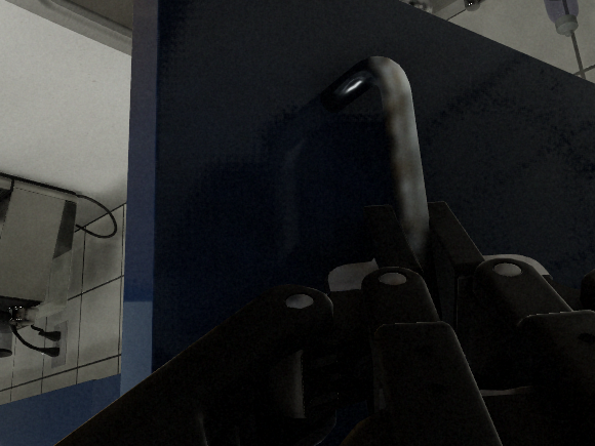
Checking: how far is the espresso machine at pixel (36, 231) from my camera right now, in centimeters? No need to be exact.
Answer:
162cm
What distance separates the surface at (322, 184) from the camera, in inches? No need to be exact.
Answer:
7in
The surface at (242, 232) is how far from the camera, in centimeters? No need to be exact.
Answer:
16cm
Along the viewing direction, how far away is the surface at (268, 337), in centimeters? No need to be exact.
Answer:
11cm
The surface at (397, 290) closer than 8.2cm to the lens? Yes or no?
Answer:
no
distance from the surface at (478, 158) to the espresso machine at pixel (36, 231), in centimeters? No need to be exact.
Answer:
155cm
